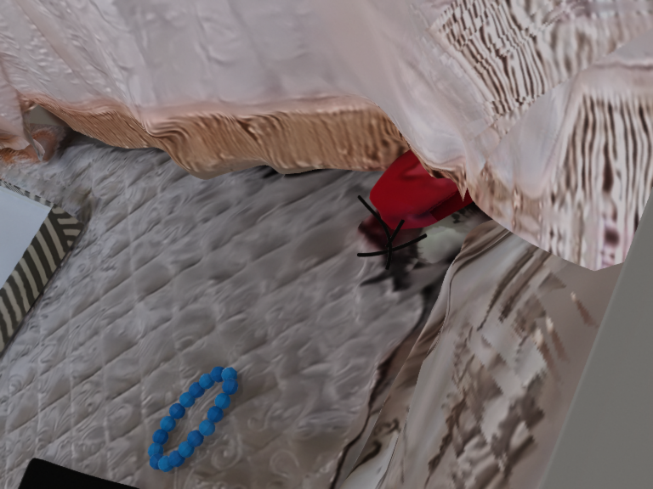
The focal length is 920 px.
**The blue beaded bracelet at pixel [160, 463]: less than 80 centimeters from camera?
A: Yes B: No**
A

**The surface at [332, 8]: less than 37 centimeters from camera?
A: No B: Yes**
A

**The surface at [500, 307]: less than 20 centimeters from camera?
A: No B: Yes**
A

